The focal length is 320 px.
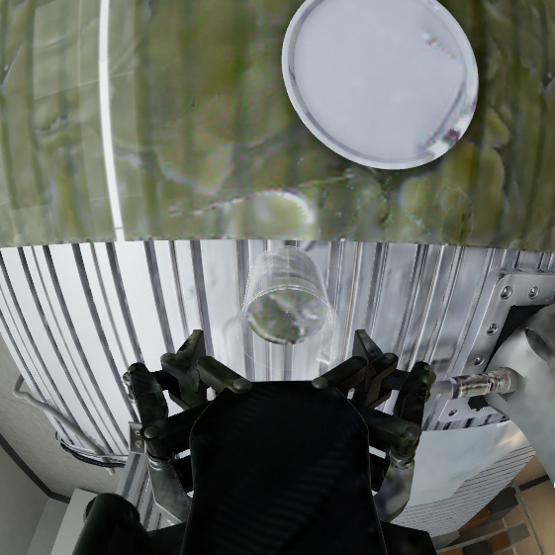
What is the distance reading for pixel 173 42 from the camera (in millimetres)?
189

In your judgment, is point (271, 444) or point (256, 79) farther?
point (256, 79)

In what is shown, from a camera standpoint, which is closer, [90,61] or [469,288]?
[90,61]

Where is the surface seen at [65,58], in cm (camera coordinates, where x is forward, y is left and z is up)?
(18.5, 17.8, 18.6)

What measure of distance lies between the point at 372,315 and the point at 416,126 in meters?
0.18

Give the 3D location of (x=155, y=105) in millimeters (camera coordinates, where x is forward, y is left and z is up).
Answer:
(212, 94, 134)

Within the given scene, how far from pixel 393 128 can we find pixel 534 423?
1.019 ft

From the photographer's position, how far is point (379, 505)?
0.09 meters

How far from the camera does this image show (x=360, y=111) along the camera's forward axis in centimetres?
20.6

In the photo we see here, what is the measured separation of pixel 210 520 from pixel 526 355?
336 mm

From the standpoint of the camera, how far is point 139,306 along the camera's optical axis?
29.4cm

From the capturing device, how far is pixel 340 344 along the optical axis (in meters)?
0.32

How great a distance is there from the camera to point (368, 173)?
0.782 ft

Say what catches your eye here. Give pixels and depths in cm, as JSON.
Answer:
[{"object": "white round plate", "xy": [349, 87], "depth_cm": 19.8}, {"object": "clear cup", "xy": [288, 338], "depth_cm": 24.0}]

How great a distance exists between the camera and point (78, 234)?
0.26 meters

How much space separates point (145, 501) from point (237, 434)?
18.63 inches

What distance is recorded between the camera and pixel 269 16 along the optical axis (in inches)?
7.18
